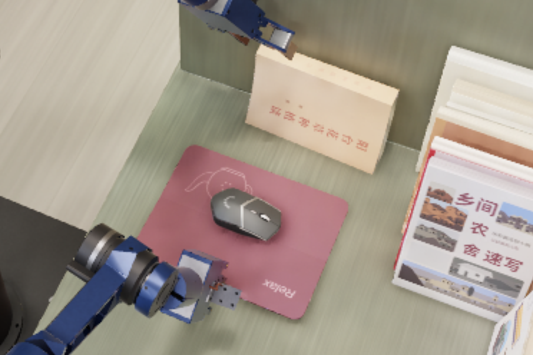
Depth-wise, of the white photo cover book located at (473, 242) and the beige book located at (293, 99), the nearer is the white photo cover book.
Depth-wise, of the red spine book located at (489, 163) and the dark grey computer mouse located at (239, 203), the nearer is the red spine book.
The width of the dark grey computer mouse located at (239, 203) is 0.2ft.
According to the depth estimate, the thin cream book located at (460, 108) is 4.8ft from the camera.
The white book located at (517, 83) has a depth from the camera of 4.7ft.
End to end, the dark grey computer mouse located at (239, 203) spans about 0.3ft.
